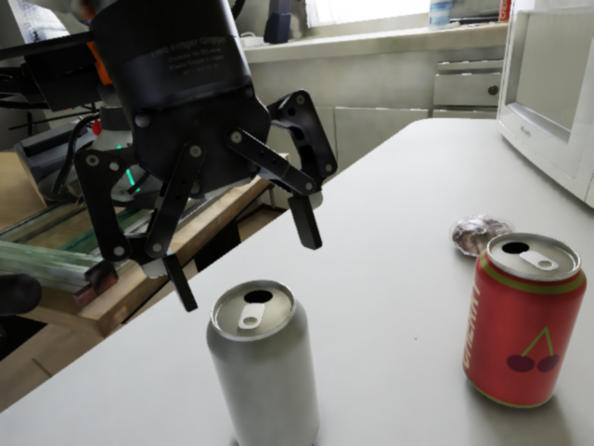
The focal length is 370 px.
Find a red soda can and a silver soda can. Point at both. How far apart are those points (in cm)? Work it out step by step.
Red soda can: at (547, 278), depth ~ 22.5 cm
Silver soda can: at (276, 329), depth ~ 21.3 cm
Difference in the image plane ~ 16.7 cm
Depth difference = 22.5 - 21.3 = 1.2 cm
Distance = sqrt(difference in the image plane**2 + depth difference**2) = sqrt(16.7**2 + 1.2**2) = 16.7 cm
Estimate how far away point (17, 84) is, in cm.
23.5
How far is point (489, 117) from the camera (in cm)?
133.1
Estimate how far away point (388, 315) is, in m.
0.38
